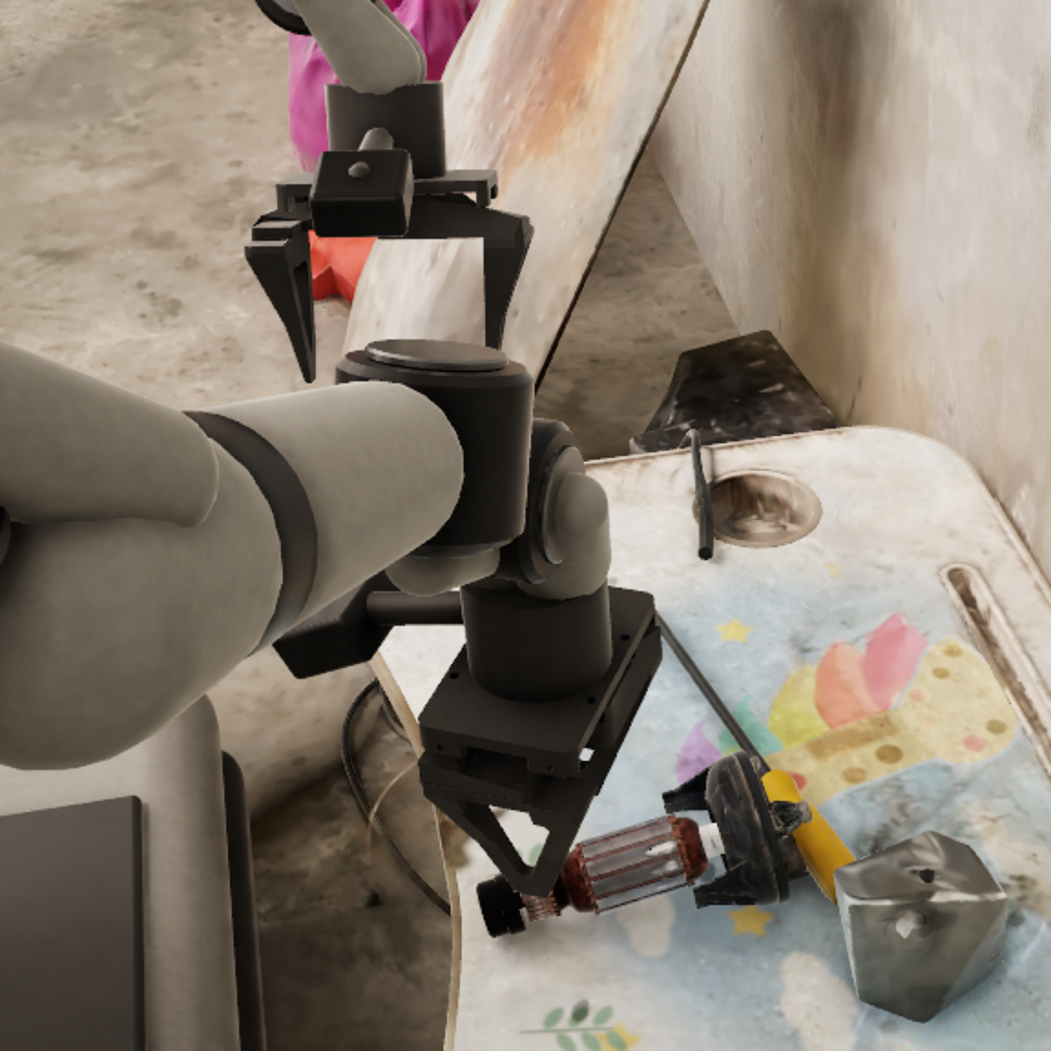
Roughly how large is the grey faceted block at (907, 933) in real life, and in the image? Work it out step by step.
True size ≈ 7.4 cm
Edge pixels: (850, 958), (1005, 893)
Size in pixels = √((1005 - 850)² + (958 - 893)²) = 168 px
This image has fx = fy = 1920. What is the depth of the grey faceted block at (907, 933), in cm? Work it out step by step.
Distance from the camera = focal length × true size / size in pixels = 1920 × 7.4 / 168 = 84.6 cm
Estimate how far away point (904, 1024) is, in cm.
85.3
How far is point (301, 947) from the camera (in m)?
1.202
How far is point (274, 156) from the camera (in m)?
2.083
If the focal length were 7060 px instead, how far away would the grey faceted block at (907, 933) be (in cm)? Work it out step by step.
Distance from the camera = focal length × true size / size in pixels = 7060 × 7.4 / 168 = 311.0 cm
